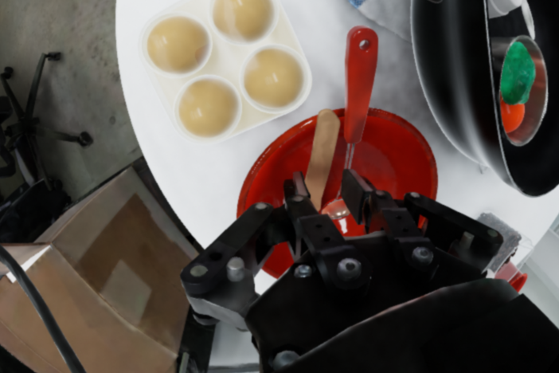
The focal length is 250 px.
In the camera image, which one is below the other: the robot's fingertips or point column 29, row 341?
Point column 29, row 341 appears below the robot's fingertips in the camera image.
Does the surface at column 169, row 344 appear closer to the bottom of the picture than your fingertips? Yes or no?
Yes.
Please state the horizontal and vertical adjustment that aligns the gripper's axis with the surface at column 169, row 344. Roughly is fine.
The sideways and vertical offset from the gripper's axis to the surface at column 169, row 344 is 18 cm left and 31 cm down.
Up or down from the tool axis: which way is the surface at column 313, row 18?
For pointing at the surface at column 313, row 18, the required vertical shift in gripper coordinates is up.
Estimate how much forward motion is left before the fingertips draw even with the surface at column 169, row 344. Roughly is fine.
Counting only the direction the gripper points, the surface at column 169, row 344 is ahead of the jaw tips by 3 cm.
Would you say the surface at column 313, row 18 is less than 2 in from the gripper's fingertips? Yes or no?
no
